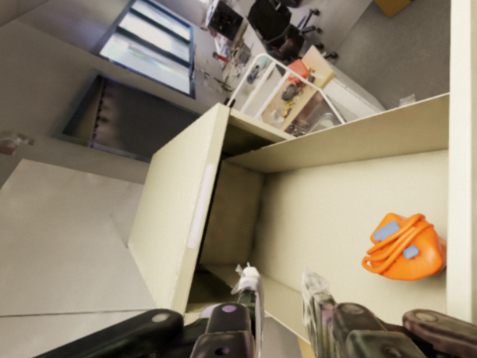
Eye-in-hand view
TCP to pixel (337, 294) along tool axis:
39.5 cm
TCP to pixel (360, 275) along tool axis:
35.7 cm
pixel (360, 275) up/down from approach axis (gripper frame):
8.7 cm down
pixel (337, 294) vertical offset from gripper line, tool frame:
13.4 cm down
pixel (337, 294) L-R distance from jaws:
14.0 cm to the right
